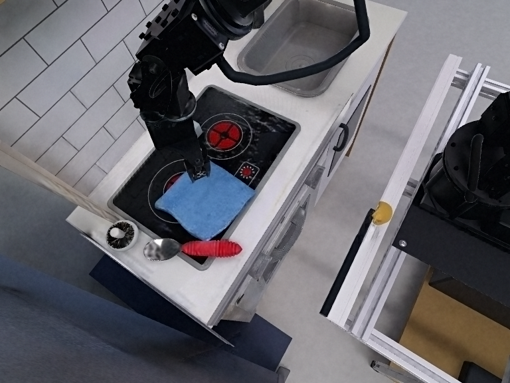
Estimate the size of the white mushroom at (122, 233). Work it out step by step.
Real size ~ 4.6 cm
Endpoints: (122, 220), (122, 252)
Size in pixels = 252 - 220 = 32 px
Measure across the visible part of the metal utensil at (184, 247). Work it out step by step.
Real size ~ 13.6 cm
Endpoints: (143, 250), (239, 245)
Size in pixels = sqrt((239 - 143)**2 + (250 - 245)**2) = 96 px
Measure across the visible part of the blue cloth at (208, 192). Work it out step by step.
Real size ~ 10.5 cm
Endpoints: (183, 227), (225, 170)
Size in pixels = sqrt((225 - 183)**2 + (227 - 170)**2) = 71 px
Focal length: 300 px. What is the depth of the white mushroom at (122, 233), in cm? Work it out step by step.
Distance from the camera = focal length * real size / size in pixels = 300 * 4.6 / 32 = 43.1 cm
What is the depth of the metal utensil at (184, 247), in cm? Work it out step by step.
Distance from the camera = focal length * real size / size in pixels = 300 * 13.6 / 96 = 42.5 cm
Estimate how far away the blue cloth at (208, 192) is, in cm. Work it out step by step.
Distance from the camera = focal length * real size / size in pixels = 300 * 10.5 / 71 = 44.4 cm
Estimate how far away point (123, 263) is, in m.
0.434
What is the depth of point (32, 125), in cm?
35.6
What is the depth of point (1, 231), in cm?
106.5
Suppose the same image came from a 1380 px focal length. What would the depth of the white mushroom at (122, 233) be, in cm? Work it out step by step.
Distance from the camera = focal length * real size / size in pixels = 1380 * 4.6 / 32 = 198.4 cm
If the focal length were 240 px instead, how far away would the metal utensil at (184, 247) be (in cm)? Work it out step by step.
Distance from the camera = focal length * real size / size in pixels = 240 * 13.6 / 96 = 34.0 cm
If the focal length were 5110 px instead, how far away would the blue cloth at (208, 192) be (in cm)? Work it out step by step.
Distance from the camera = focal length * real size / size in pixels = 5110 * 10.5 / 71 = 755.7 cm
